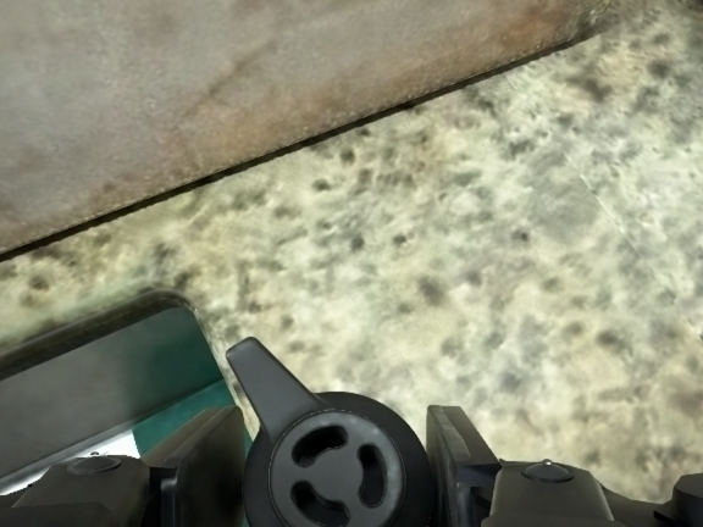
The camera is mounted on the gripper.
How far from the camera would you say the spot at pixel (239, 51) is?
24.9 cm
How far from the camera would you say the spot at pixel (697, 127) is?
29.9 cm
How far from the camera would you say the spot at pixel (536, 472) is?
7.0 cm
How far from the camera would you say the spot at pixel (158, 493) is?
7.8 cm
